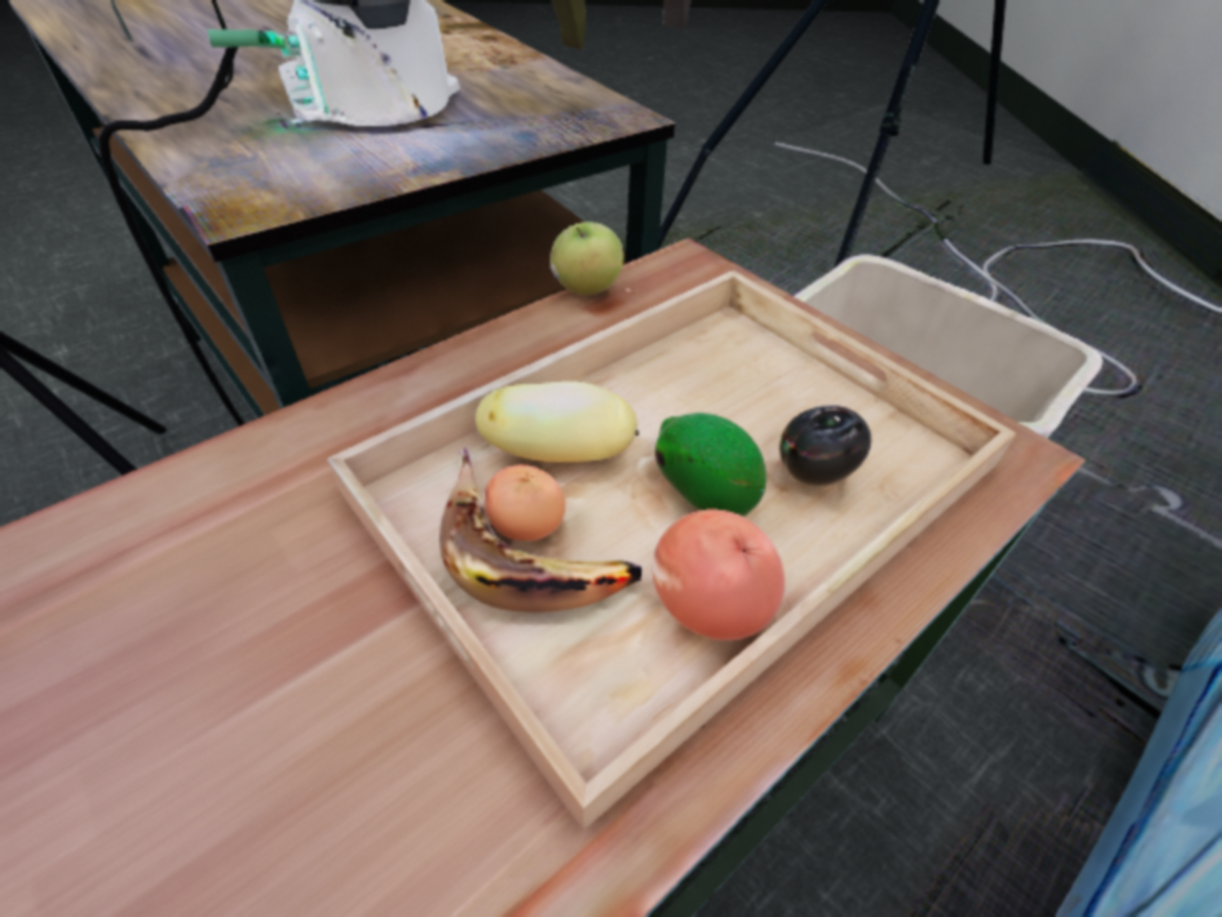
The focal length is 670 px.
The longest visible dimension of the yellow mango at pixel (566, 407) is 11.7 centimetres.
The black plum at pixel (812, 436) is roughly 6.2 centimetres across.
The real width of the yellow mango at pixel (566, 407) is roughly 5.8 centimetres.
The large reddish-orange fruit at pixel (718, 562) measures 7.5 centimetres across.
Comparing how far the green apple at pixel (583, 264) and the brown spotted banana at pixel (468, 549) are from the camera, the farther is the green apple.
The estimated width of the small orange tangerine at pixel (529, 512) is 5.3 centimetres.
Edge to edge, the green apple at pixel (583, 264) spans 6.9 centimetres.
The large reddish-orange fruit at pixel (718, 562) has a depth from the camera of 36.9 centimetres.
